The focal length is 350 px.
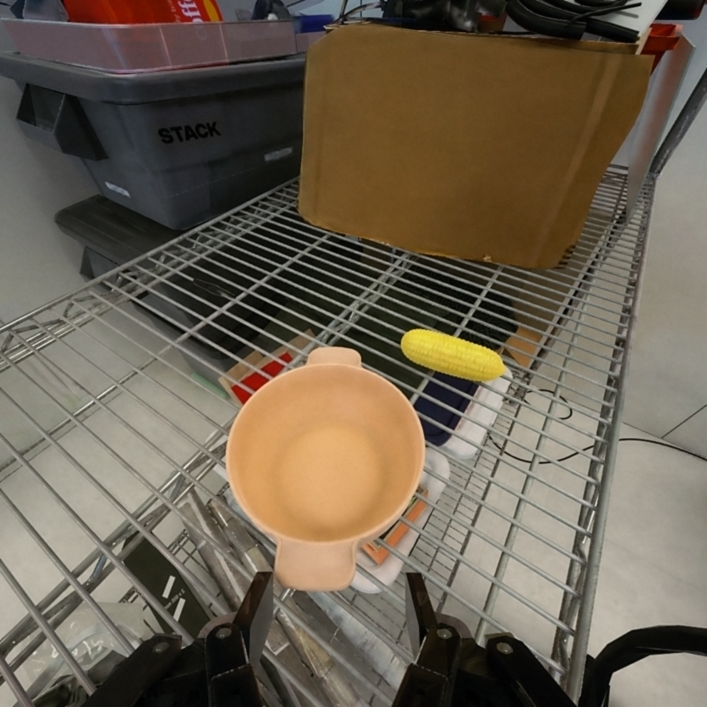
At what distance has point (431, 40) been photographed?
0.362m

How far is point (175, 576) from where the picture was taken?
603mm

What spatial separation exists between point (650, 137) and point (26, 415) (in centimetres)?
81.3

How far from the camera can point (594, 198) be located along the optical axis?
57.3 centimetres

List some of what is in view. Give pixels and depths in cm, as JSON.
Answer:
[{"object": "peach bowl", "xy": [302, 436], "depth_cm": 26.4}, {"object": "cardboard box", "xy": [462, 183], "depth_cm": 39.7}, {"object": "thin grey panel", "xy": [671, 81], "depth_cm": 45.4}]

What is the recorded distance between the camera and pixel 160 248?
451 mm

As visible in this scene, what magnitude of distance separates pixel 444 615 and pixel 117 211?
3.183 feet

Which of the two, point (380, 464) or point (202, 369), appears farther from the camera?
point (202, 369)

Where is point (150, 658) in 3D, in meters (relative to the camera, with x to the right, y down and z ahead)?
(-0.064, 0.095, 0.108)

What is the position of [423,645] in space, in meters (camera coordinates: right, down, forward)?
(0.023, 0.096, 0.113)

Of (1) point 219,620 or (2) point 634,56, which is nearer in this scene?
(1) point 219,620

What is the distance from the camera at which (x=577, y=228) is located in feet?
1.285

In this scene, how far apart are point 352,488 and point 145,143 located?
585 millimetres

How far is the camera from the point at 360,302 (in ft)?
1.300

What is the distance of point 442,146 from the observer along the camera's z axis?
1.287ft

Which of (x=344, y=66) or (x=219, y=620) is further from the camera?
(x=344, y=66)

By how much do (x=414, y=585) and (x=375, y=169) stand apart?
436mm

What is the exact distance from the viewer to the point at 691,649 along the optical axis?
0.252 ft
